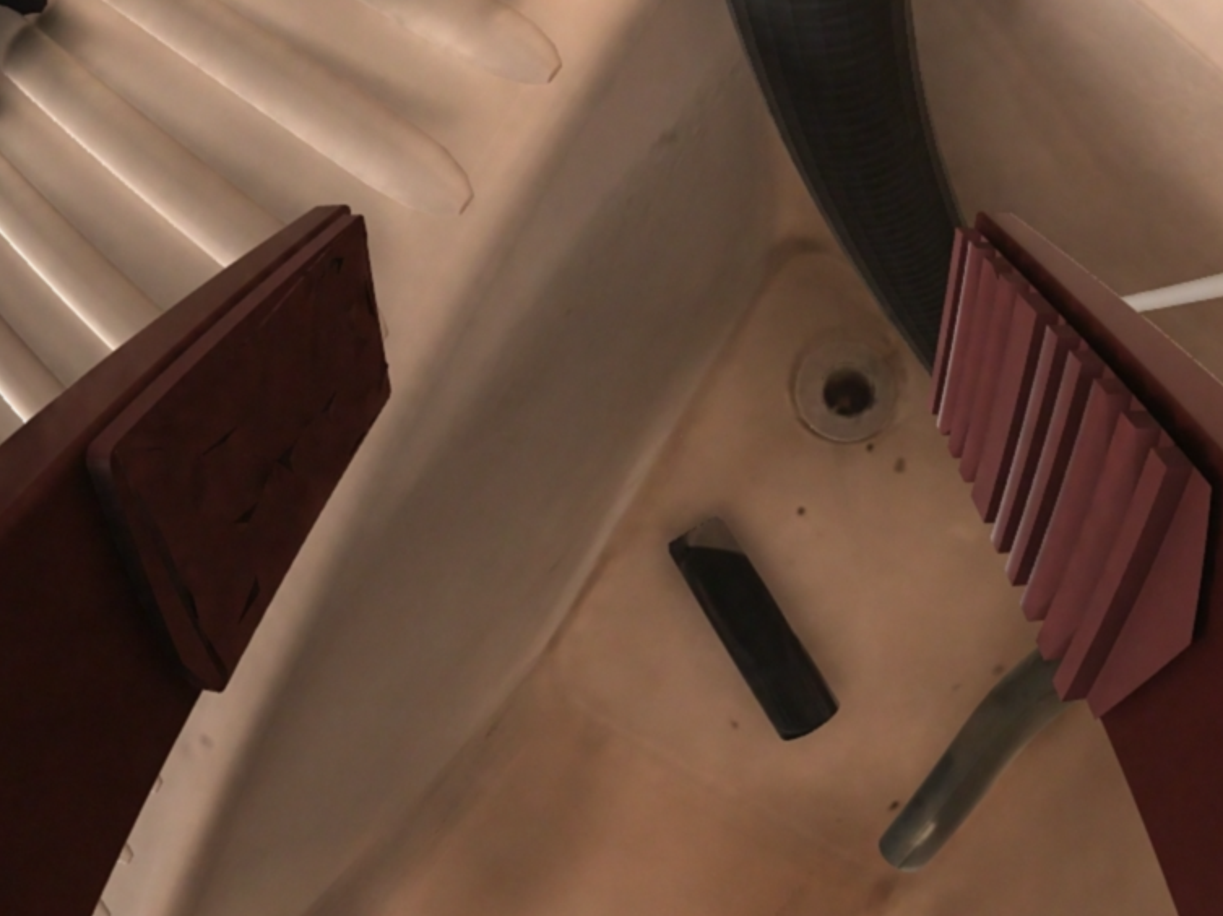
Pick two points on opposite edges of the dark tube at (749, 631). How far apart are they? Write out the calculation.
Real size: about 3.3 cm
Edges: (724, 647), (782, 611)
Size in pixels = sqrt((782 - 724)^2 + (647 - 611)^2) = 68 px
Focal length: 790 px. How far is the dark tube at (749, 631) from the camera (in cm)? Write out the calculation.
Depth = focal length * real size / size in pixels = 790 * 3.3 / 68 = 38.3 cm
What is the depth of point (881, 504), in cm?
38.0
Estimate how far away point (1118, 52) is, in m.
0.143
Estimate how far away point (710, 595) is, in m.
0.361
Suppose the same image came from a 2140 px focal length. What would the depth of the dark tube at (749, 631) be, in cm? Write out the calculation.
Depth = focal length * real size / size in pixels = 2140 * 3.3 / 68 = 103.9 cm
